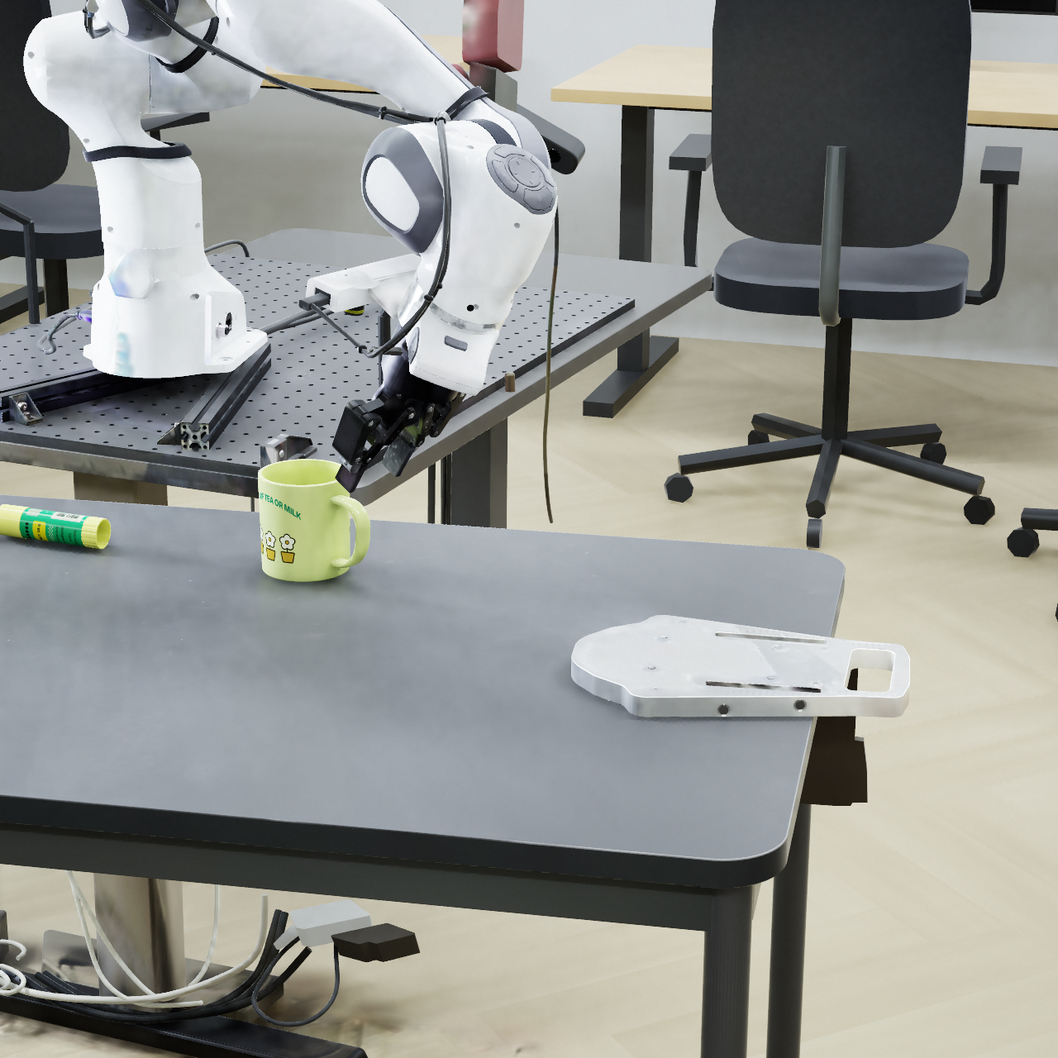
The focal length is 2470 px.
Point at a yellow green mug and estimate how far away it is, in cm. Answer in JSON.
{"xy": [305, 493], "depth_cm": 227.6}
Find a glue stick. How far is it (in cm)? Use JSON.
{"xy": [45, 531], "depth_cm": 239.4}
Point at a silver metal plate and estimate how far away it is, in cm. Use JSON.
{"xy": [761, 665], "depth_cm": 206.8}
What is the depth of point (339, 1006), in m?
3.019
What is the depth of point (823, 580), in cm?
231.9
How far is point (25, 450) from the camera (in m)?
2.665
